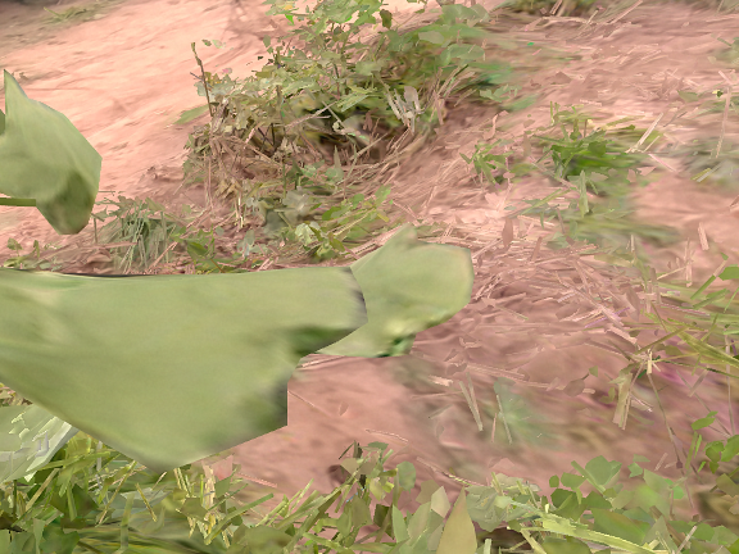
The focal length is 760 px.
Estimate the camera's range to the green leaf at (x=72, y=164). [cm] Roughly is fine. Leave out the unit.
35
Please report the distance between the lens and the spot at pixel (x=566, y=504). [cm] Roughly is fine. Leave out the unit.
60
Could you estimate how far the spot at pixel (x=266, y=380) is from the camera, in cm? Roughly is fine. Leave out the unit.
19
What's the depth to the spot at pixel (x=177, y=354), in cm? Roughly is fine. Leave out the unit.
19
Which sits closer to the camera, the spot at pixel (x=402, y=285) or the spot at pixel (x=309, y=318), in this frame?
spot at pixel (x=309, y=318)
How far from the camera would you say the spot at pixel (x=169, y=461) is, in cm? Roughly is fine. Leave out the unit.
17
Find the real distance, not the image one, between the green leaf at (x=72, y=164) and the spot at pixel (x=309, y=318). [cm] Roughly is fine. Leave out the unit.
19
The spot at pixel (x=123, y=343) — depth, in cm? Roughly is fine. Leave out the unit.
19
